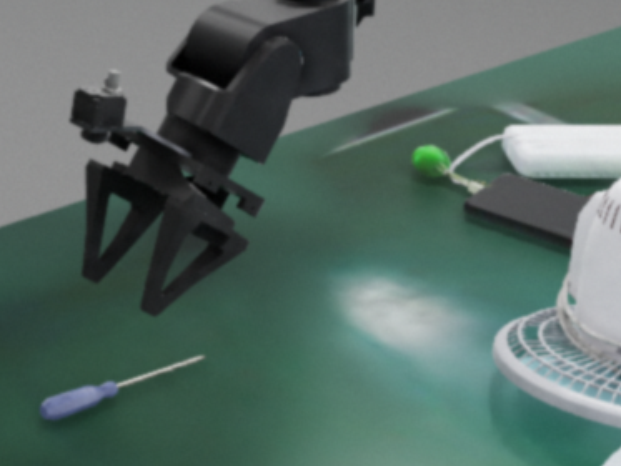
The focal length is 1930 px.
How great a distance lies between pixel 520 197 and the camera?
1635 mm

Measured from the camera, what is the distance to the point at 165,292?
1.256 meters

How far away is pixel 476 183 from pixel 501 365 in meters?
0.337

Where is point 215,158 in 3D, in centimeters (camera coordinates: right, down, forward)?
(-6.2, -4.8, 125.8)

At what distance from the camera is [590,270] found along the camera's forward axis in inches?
52.87

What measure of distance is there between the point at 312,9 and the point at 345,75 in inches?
2.33

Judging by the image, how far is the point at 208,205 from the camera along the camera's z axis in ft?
4.037

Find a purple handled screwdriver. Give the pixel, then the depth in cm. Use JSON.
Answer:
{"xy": [74, 400], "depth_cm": 131.2}

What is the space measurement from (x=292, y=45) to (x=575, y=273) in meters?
0.284

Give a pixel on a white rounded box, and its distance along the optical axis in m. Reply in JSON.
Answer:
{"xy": [600, 158], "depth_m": 1.696}

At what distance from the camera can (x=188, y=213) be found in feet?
4.005

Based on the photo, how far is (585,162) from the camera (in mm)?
1695

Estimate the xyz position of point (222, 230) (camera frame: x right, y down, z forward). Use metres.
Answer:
(-0.057, -0.002, 1.244)

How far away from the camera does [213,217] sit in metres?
1.237

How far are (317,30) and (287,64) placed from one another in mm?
38

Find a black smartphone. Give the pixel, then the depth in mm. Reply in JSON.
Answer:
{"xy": [551, 203], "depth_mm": 1627}

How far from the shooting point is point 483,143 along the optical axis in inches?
67.37
